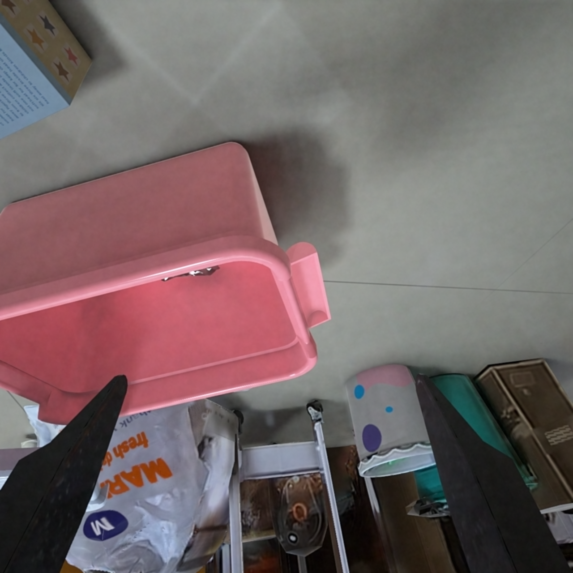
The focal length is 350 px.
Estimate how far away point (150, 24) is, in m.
0.241
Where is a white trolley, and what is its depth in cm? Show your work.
Location: (297, 509)
Edge pixels: (229, 502), (332, 486)
Apparent span = sqrt((332 - 229)^2 + (502 - 486)^2) = 104 px
True span ≈ 20.9 cm
Depth = focal length * true span / apparent span = 350 * 20.9 / 104 = 70.3 cm
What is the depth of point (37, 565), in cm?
7.9
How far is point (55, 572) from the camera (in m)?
0.085
